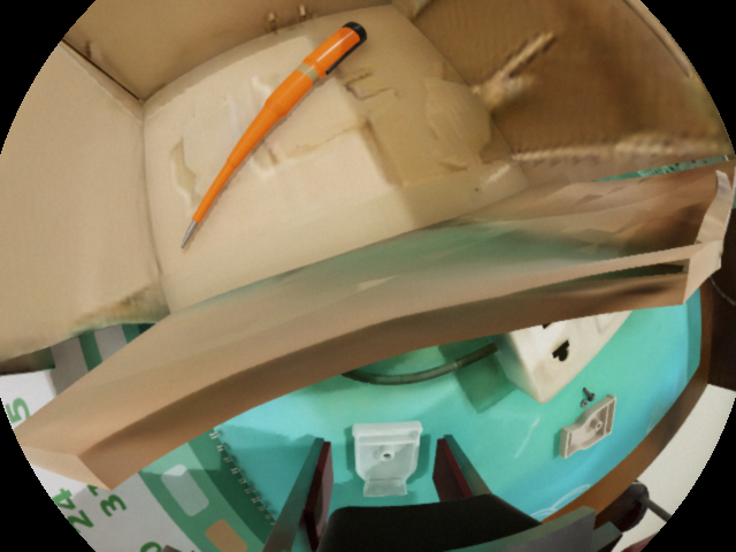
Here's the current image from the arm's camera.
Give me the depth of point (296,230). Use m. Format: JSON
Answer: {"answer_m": 0.103}
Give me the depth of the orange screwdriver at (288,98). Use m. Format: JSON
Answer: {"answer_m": 0.094}
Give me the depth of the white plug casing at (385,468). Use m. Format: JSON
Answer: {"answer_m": 0.102}
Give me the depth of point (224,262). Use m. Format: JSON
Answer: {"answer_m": 0.103}
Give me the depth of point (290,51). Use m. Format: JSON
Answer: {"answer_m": 0.106}
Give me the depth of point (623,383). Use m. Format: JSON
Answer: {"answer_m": 0.104}
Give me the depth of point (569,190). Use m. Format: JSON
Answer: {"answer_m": 0.075}
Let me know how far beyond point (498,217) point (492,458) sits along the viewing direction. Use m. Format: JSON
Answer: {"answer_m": 0.022}
